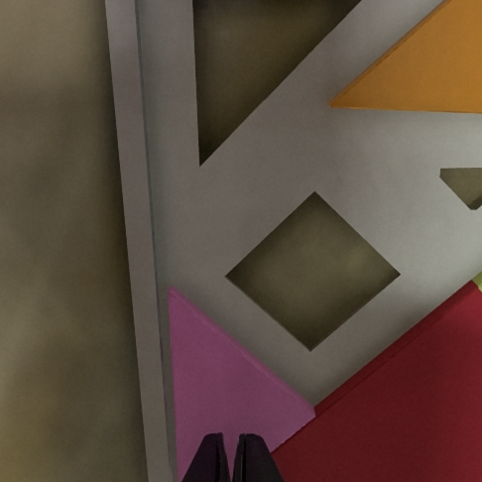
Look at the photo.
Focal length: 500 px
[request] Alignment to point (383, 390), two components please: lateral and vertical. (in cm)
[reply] Move the gripper 3.0 centimetres right and 0.9 centimetres up.
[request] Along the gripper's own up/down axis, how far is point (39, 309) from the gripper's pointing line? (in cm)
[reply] 2.2 centimetres up in the wrist view.
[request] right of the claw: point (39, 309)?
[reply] no
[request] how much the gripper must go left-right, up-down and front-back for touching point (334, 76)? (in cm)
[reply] 1.8 centimetres right, 6.9 centimetres up and 1.4 centimetres forward to get there.
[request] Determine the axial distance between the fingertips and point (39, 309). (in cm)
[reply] Still 1.7 centimetres.
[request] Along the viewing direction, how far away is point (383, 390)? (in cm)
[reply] I'd say 10.0 centimetres.
